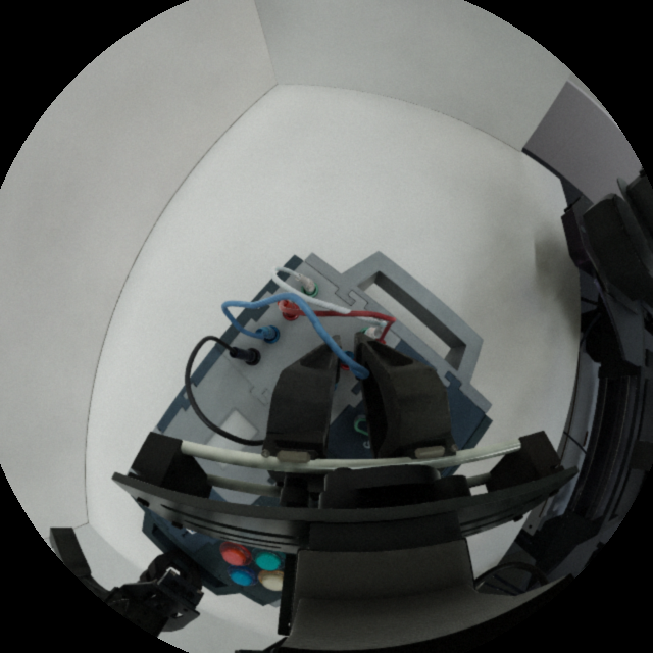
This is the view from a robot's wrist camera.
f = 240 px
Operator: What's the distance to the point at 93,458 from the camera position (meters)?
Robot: 0.244 meters
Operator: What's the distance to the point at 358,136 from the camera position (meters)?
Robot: 0.327 meters
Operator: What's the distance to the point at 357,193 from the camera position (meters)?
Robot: 0.302 meters
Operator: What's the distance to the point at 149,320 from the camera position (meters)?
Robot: 0.281 meters
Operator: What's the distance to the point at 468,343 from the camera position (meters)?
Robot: 0.175 meters
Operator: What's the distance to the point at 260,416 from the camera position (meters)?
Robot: 0.171 meters
